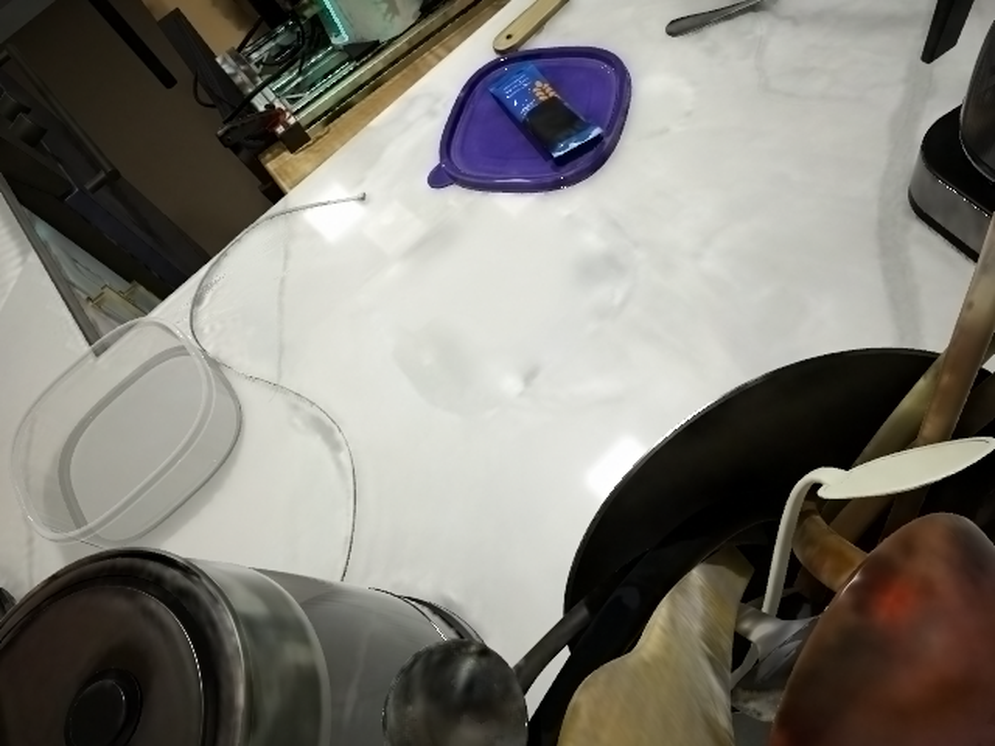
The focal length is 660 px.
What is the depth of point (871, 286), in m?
0.449
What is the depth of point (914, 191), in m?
0.450
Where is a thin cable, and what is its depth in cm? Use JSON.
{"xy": [363, 198], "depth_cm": 63.1}
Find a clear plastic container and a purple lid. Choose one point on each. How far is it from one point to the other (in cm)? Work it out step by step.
Clear plastic container: at (120, 428), depth ≈ 59.3 cm
Purple lid: at (474, 128), depth ≈ 63.0 cm
Difference in the image plane ≈ 42.3 cm
Depth difference = 63.0 - 59.3 = 3.7 cm
Straight-line distance = sqrt(difference in the image plane^2 + depth difference^2) = sqrt(42.3^2 + 3.7^2) = 42.5 cm
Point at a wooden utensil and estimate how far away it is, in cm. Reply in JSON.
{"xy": [964, 342], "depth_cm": 24.7}
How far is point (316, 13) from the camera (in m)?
1.083
